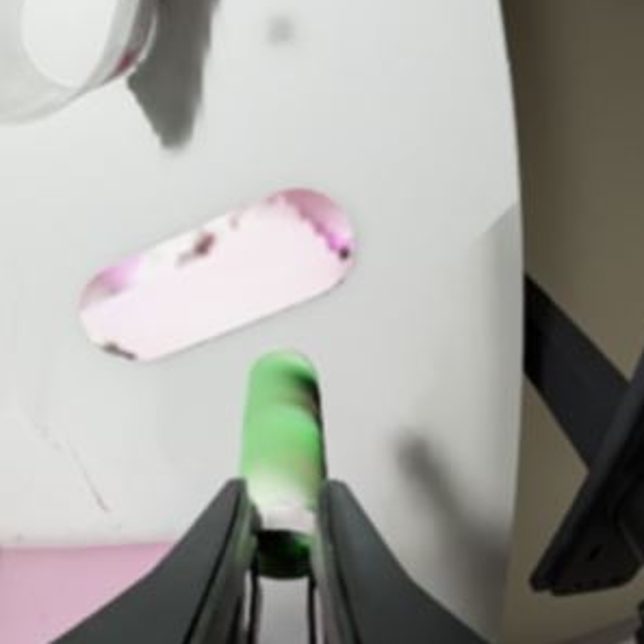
Input: depth of the pink oval slab at (298, 239)
[mm]
Output: Roughly 232 mm
Input: Tell me which of the surface at (547, 480) and the surface at (556, 558) sits nearer to the lens.
Output: The surface at (556, 558)
Input: The surface at (144, 322) vs the surface at (599, 135): is the first one farther from the camera?
Output: No
Input: Please report the distance between the lens and the surface at (627, 551). [mm]
Output: Roughly 319 mm
Input: Estimate how far from the lens the surface at (536, 61) is. [mm]
Output: Roughly 922 mm
Input: how far away is the surface at (269, 196) from the camera in this shot
[mm]
Output: Roughly 223 mm
Input: Could you work out the distance between the pink oval slab at (298, 239) and the surface at (556, 558)? [mm]
Output: Roughly 267 mm
Input: I need the actual distance from the surface at (547, 480) to the surface at (627, 551), not the on-screen one. [mm]
Output: Roughly 1186 mm
